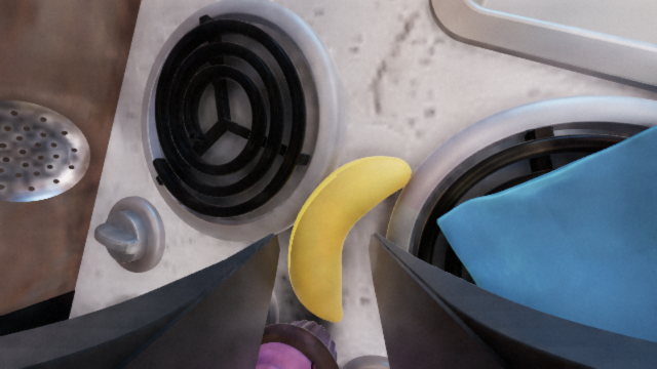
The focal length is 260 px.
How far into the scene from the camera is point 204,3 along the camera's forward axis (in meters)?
0.155

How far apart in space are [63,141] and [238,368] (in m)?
0.177

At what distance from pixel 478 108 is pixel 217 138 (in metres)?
0.133

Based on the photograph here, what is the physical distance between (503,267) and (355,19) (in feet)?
0.408

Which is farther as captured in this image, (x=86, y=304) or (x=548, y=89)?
(x=86, y=304)

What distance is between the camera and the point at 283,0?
13.9 centimetres

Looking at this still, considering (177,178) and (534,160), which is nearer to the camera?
(534,160)

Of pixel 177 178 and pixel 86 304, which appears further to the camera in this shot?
pixel 86 304

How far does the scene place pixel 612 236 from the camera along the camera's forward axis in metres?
0.081

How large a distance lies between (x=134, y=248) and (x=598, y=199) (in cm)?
23.0

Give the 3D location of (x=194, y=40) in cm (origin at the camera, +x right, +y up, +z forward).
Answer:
(-7.2, 7.7, 13.8)

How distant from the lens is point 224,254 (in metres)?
0.161

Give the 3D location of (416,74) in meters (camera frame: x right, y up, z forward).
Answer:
(0.040, 0.051, 0.119)

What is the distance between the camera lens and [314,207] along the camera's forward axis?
11.2cm

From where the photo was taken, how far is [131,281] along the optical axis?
191 millimetres

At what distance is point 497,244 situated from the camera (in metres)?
0.090

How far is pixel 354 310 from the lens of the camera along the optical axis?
13.5 centimetres

